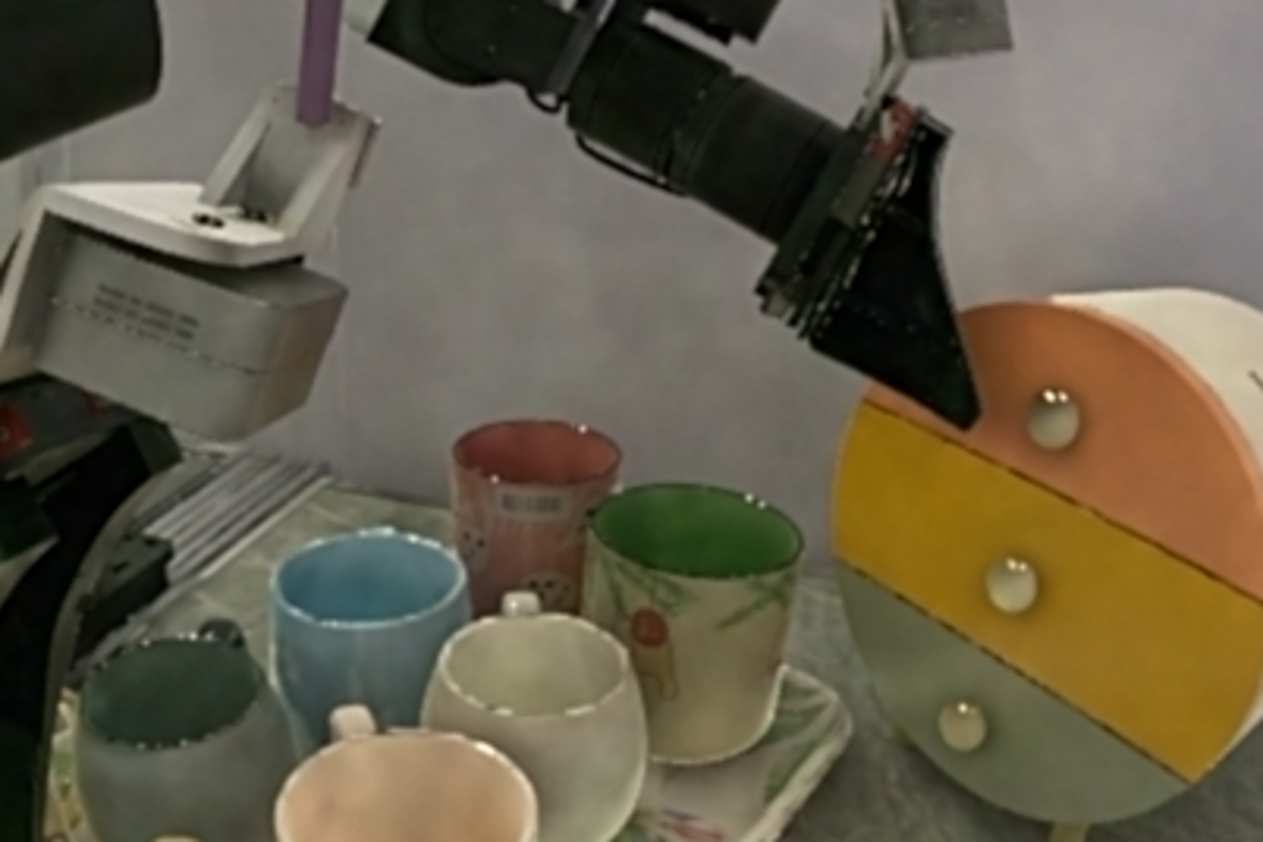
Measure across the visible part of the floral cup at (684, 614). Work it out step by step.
Actual size ≈ 14.2 cm
Endpoints: (664, 759), (703, 487)
Size in pixels = √((703 - 664)² + (759 - 487)²) = 275 px
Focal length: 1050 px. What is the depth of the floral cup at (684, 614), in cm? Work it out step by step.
Distance = focal length · actual size / size in pixels = 1050 · 14.2 / 275 = 54.2 cm
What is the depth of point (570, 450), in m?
0.578
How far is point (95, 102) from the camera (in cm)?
20.9
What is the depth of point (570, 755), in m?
0.396
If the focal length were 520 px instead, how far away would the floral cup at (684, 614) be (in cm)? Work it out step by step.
Distance = focal length · actual size / size in pixels = 520 · 14.2 / 275 = 26.9 cm
